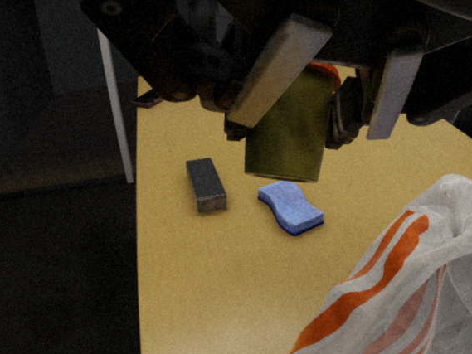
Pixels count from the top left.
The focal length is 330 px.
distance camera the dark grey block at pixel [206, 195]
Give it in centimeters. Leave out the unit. 53.9
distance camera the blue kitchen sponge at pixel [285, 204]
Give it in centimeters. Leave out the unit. 51.8
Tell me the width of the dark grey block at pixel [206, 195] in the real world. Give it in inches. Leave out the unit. 2.0
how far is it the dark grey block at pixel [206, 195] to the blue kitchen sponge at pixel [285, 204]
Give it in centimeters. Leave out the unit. 12.9
